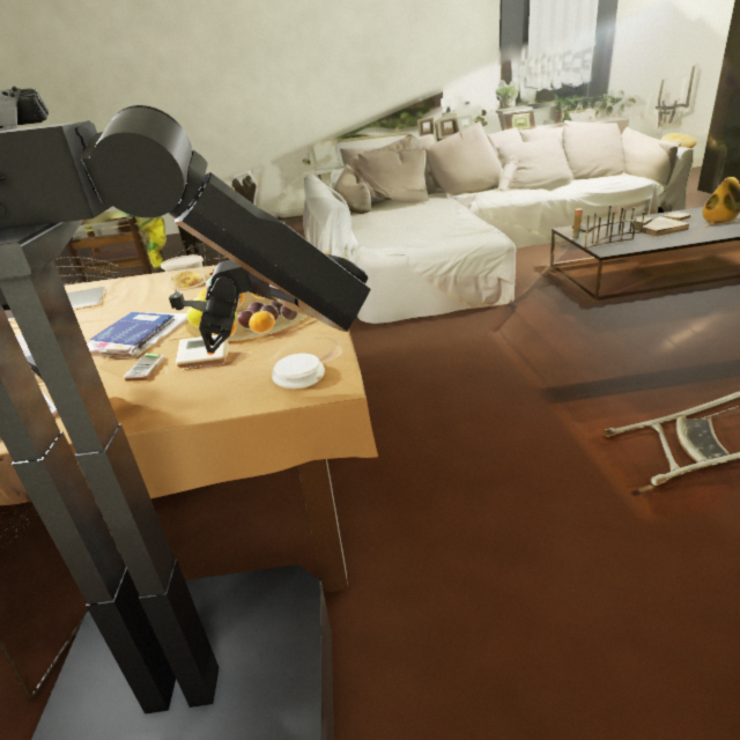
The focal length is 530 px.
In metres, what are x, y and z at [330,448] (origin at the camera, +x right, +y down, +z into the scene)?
(-0.093, 0.182, 1.240)

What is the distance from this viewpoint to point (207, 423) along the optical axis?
3.836ft

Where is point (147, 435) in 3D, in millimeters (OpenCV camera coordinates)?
(-486, 143, 1161)

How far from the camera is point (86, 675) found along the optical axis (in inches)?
47.65

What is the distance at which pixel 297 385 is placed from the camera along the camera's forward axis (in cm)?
124.8

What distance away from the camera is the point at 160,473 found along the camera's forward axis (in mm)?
1203

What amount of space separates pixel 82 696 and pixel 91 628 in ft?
0.583

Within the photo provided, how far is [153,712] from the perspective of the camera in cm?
112.3

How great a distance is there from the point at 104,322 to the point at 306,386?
2.983ft

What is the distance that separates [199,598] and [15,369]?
0.840 meters

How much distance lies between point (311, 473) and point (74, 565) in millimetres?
619

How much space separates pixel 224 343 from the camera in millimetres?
1422

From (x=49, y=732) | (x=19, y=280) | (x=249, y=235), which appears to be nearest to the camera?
(x=19, y=280)

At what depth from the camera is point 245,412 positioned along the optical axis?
3.904 ft

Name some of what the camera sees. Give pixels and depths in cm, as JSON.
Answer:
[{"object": "round white scale", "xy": [313, 370], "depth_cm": 126.4}, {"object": "silver pocket scale", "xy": [124, 359], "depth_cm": 143.1}, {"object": "silver laptop", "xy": [97, 294], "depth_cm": 198.7}, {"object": "blue spiral notebook", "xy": [128, 328], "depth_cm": 158.8}]

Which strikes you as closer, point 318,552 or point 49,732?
point 49,732

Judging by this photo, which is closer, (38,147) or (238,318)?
(38,147)

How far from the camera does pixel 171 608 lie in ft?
3.200
